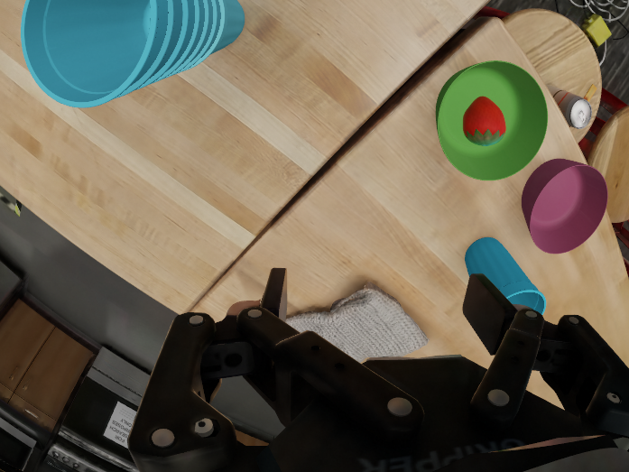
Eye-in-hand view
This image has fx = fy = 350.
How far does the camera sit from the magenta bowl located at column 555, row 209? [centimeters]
38.1
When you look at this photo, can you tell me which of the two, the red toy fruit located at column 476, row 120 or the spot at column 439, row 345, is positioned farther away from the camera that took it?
spot at column 439, row 345
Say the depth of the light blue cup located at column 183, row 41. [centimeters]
14.3
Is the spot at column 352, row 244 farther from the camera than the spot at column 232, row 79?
yes
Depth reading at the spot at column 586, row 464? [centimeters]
2.9
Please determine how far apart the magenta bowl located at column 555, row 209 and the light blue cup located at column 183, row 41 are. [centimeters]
44.7
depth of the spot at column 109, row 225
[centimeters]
42.1
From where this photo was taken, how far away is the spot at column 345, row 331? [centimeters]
47.1
